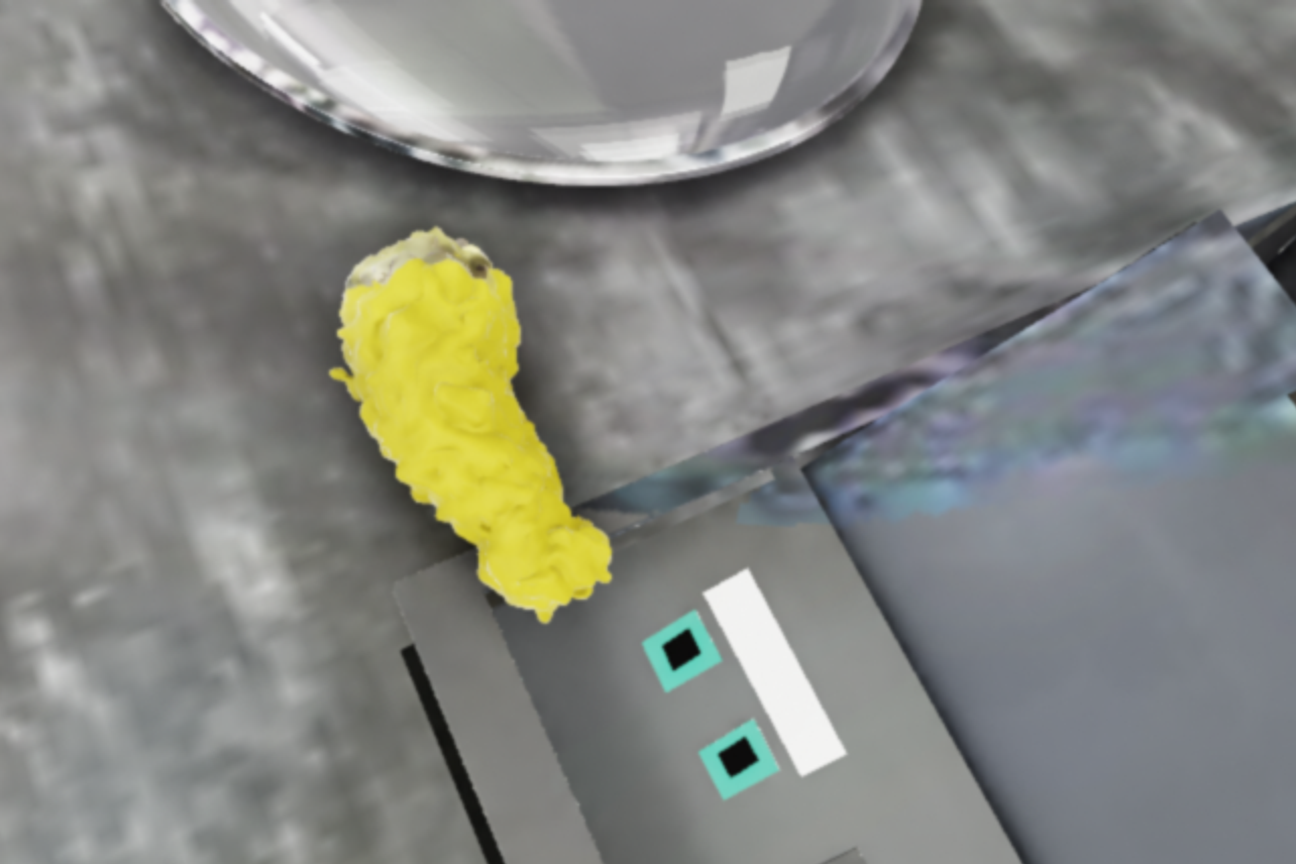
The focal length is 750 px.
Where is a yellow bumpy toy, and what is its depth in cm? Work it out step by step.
Pixel: (453, 344)
Edges: (374, 256), (592, 587)
Apparent size = sqrt((592 - 374)**2 + (587 - 256)**2) = 396 px
Physical size ~ 7.9 cm
Depth = focal length * physical size / apparent size = 750 * 7.9 / 396 = 15.0 cm
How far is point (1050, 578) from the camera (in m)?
0.160
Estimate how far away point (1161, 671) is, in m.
0.150
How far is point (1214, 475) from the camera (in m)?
0.142
